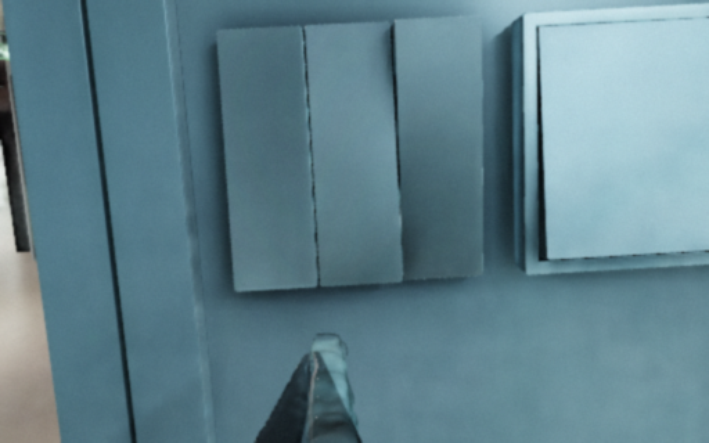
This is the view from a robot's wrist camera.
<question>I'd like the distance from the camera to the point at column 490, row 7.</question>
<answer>17.9 cm</answer>
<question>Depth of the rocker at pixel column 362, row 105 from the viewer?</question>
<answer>17.3 cm</answer>
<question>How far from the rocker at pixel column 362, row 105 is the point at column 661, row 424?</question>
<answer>16.3 cm</answer>
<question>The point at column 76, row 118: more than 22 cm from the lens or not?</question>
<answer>no</answer>
